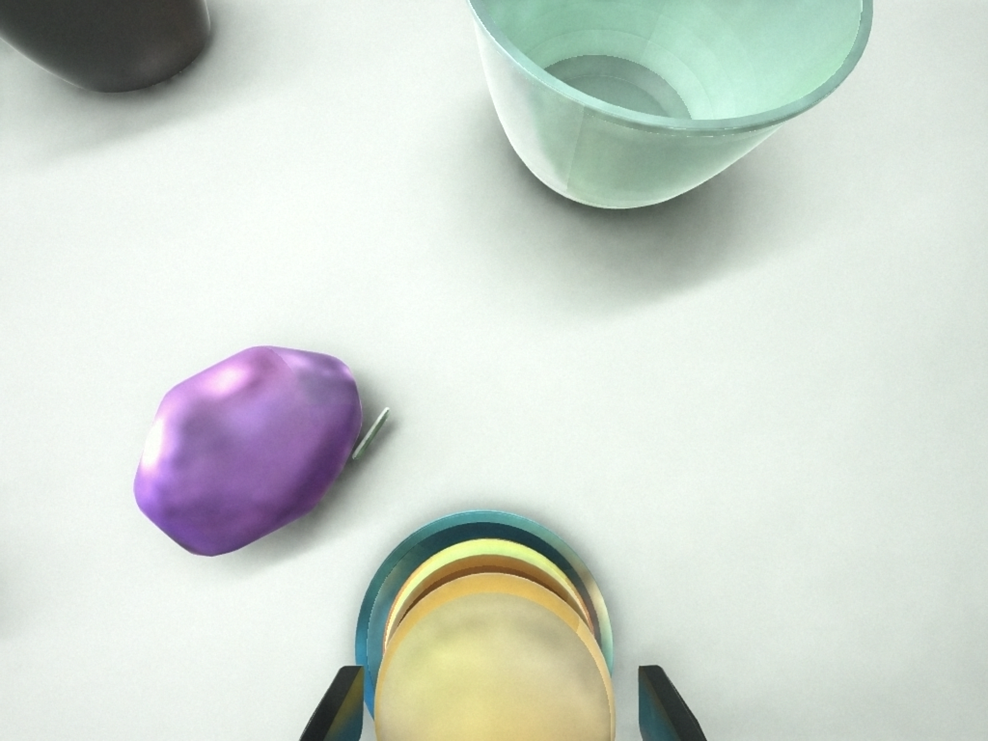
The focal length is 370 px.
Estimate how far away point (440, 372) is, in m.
0.186
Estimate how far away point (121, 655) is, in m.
0.154
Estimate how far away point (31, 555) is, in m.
0.163
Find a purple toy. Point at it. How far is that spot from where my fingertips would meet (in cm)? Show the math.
Where the fingertips would meet: at (499, 665), depth ≈ 13.0 cm
Purple toy: at (256, 407), depth ≈ 12.1 cm
Forward = object depth − fingertip depth = 12.1 − 13.0 = -0.9 cm
Right of the fingertips ≈ -7.9 cm
Down from the fingertips ≈ -9.1 cm
Distance = √(forward² + right² + down²) = √((-0.9)² + (-7.9)² + (-9.1)²) = 12.1 cm
